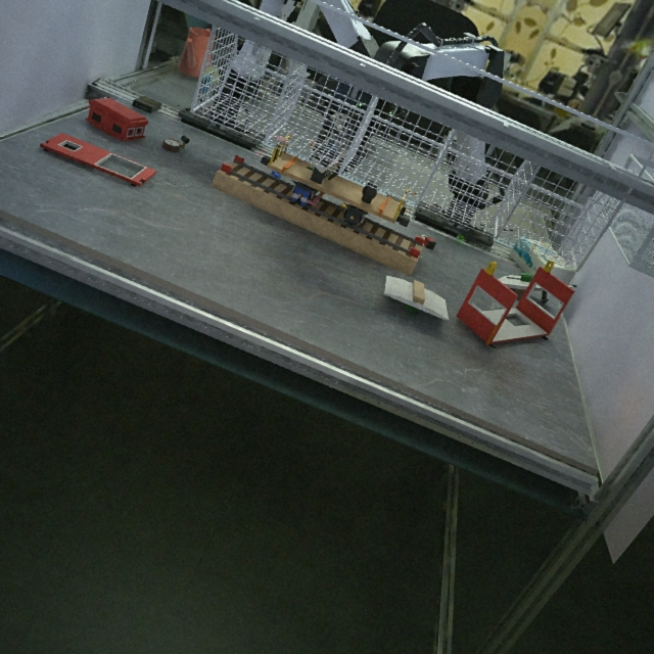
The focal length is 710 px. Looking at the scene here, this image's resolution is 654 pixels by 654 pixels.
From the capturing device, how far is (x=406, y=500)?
2.013 meters

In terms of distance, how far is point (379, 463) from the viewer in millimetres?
2108

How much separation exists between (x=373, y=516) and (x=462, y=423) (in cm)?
96.0

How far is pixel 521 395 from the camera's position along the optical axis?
1.143m

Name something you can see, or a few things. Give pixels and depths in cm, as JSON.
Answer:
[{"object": "long white wire basket", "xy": [496, 234], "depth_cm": 89.4}, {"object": "cabin", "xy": [533, 319], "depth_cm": 138.1}, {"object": "cupola", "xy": [128, 119], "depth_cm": 141.6}, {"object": "track", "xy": [371, 234], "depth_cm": 139.5}, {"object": "roof", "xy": [413, 293], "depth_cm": 124.3}]

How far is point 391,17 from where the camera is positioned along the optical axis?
2944 mm

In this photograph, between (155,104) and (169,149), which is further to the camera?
(155,104)

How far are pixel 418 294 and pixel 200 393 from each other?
1.036 m

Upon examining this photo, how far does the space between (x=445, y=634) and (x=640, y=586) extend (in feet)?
2.956

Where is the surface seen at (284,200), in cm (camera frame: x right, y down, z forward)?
(-8.4, -24.9, 139.7)

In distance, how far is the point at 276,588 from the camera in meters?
1.605

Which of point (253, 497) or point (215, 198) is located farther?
point (253, 497)

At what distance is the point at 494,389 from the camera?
1.127m

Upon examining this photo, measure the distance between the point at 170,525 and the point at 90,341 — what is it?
0.706m

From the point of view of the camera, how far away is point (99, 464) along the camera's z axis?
172.3 centimetres

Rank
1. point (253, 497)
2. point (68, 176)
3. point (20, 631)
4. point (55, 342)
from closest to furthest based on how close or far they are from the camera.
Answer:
point (68, 176) < point (20, 631) < point (253, 497) < point (55, 342)

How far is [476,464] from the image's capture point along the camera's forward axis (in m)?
1.074

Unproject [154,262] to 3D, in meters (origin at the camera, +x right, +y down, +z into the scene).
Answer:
(-0.262, -0.099, 1.077)
